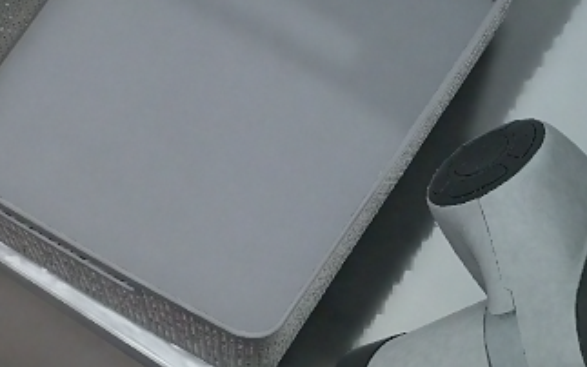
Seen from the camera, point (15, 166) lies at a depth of 5 feet.
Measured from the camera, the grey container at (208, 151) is 5 feet away.
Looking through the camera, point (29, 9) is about 5 feet away.
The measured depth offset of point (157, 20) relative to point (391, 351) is 1 foot.
